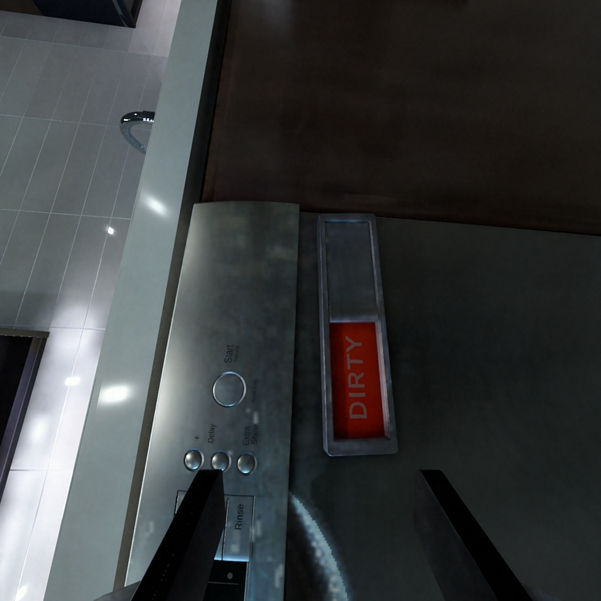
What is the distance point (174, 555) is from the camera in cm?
4.8

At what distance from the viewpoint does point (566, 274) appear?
208mm

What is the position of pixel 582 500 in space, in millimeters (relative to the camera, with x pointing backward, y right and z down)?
(-161, 202, 143)

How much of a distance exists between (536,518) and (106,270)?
42.22 inches

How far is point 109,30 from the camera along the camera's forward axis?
101.2cm

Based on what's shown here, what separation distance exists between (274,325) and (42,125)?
1416 mm

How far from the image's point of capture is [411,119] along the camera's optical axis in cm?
25.8

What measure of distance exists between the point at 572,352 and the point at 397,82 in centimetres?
33.3

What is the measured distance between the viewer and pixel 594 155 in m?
0.270

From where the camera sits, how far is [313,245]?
0.195 meters

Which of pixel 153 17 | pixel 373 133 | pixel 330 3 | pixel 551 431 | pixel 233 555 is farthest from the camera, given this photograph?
pixel 153 17

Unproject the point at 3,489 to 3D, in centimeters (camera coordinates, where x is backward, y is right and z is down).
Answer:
(-62.3, -82.3, 52.4)

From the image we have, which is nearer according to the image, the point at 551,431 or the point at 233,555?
the point at 233,555

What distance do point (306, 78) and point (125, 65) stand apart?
1.300 m

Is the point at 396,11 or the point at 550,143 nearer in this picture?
the point at 550,143

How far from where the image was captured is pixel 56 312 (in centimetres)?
73.7

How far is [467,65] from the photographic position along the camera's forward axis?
28.5 cm
